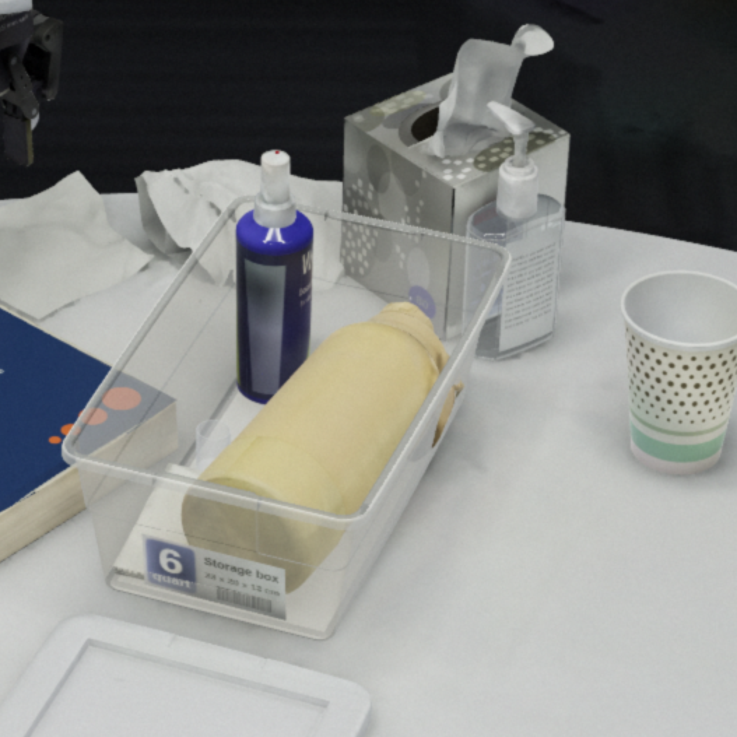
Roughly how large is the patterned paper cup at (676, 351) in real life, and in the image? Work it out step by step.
True size ~ 13.2 cm
Endpoints: (646, 465), (698, 271)
Apparent size = sqrt((698 - 646)**2 + (465 - 271)**2) = 201 px
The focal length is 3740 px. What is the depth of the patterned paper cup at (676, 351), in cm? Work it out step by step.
Distance from the camera = focal length * true size / apparent size = 3740 * 13.2 / 201 = 245.6 cm
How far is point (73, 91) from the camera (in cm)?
431.9
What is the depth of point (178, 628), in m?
2.33
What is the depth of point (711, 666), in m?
2.29
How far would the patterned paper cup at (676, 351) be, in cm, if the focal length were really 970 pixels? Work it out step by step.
Distance from the camera = focal length * true size / apparent size = 970 * 13.2 / 201 = 63.7 cm
